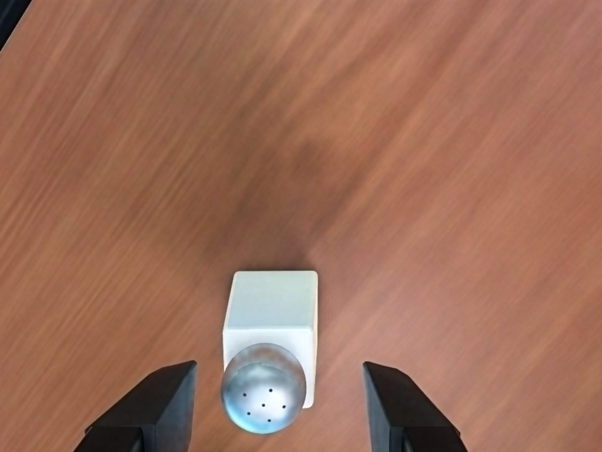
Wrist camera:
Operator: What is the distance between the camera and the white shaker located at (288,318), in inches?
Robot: I'd say 5.6in.
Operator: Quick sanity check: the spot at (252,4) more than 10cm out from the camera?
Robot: yes
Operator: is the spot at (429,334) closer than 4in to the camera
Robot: no
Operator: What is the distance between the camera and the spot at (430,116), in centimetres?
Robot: I'd say 17.8cm.
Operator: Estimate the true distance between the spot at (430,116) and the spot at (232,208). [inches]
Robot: They're about 3.6in apart.
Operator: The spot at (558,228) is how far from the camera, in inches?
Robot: 7.4in, roughly.
